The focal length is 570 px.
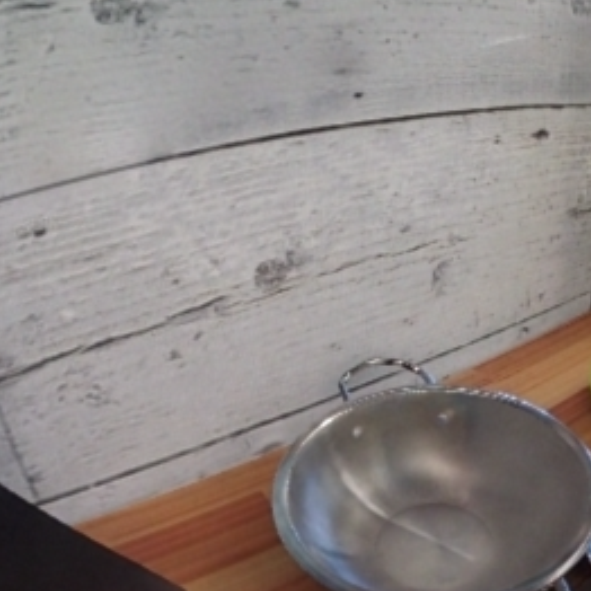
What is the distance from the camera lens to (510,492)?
17.3 centimetres

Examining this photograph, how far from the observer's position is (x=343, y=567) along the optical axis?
157mm

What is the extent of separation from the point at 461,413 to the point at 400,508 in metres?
0.040

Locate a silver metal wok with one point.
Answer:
(445, 465)

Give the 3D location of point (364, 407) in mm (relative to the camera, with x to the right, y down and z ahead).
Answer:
(24, 39, 193)

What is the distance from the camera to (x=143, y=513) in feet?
0.640

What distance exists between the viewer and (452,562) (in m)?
0.156

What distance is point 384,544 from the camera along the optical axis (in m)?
0.168

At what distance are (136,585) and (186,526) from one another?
0.144 metres

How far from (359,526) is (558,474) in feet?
0.220

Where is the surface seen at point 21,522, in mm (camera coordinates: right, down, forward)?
(-20, 16, 36)

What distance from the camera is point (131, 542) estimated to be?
7.14 inches

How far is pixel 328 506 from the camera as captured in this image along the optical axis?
0.578ft

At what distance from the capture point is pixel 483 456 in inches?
7.32
